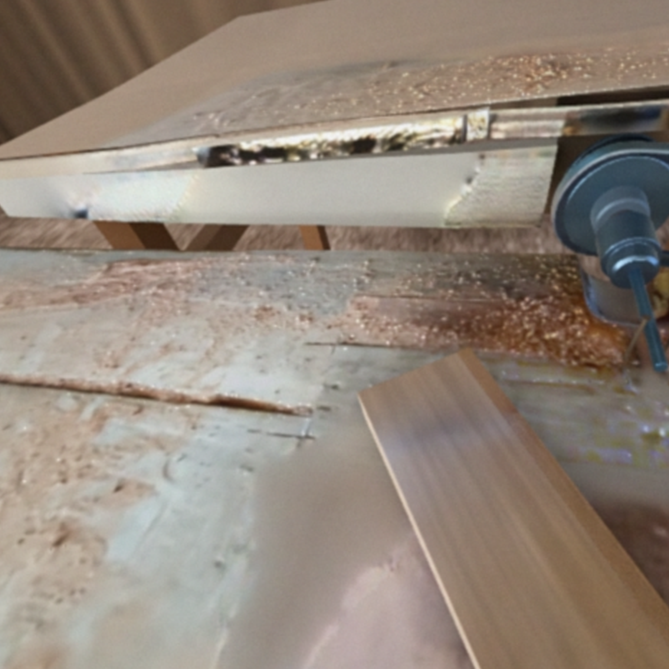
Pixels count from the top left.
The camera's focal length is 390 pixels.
<question>Looking at this frame, should the TCP go left to align with the blue-grey pulley at (602, 207)?</question>
<answer>no</answer>
<question>Pixel (625, 169) is the target. How far do I shift sideways and vertically to align?</question>
<answer>right by 0.199m, up by 0.278m</answer>
<question>how far left right up down to get on pixel (537, 217)</question>
<answer>right by 0.160m, up by 0.277m</answer>
<question>Estimate how far pixel (512, 466) sits to the left or right of the gripper tips.</question>
<answer>right by 0.065m</answer>
<question>wrist view, how much up or down to line the jaws with the blue-grey pulley at (602, 207)?</question>
<answer>up by 0.250m</answer>
<question>Based on the hand-eye camera, up or down to aim at pixel (512, 466)?</question>
<answer>up</answer>
